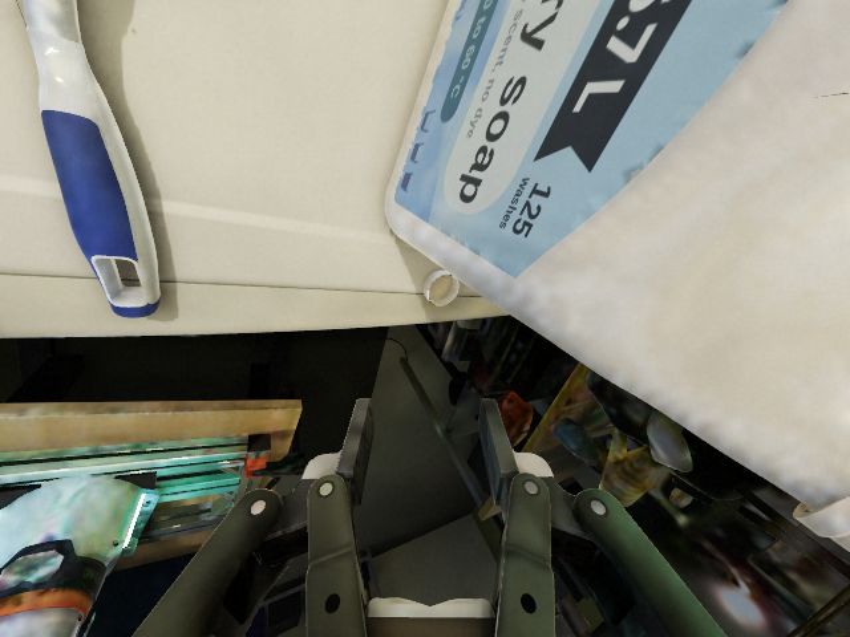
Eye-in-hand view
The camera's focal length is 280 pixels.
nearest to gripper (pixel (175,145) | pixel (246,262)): pixel (246,262)
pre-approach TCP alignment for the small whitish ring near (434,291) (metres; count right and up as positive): 0.008, 0.001
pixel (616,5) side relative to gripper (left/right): right
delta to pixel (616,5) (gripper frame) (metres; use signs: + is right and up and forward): 0.053, 0.145, 0.009
